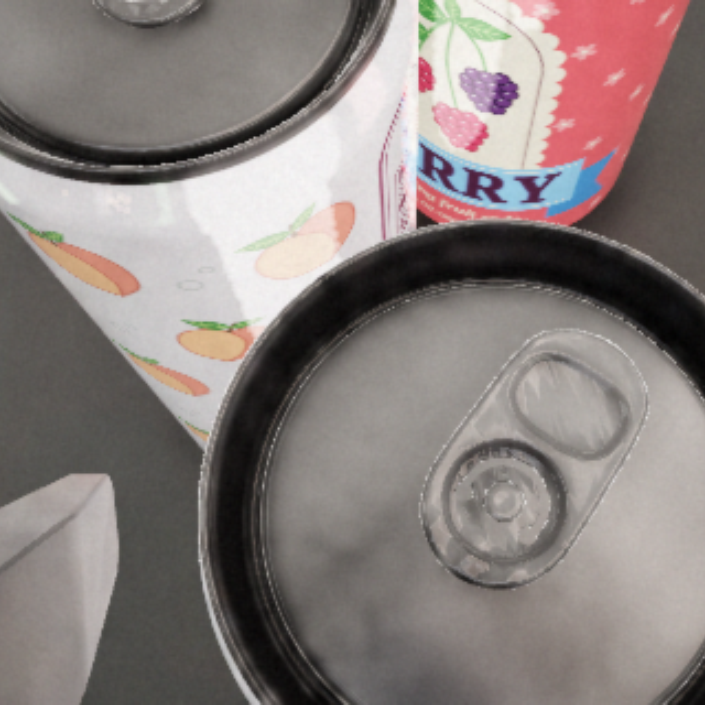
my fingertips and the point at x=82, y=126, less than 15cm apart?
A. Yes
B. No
A
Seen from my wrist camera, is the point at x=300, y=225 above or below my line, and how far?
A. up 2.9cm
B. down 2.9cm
A
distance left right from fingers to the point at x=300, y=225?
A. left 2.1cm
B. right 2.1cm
A
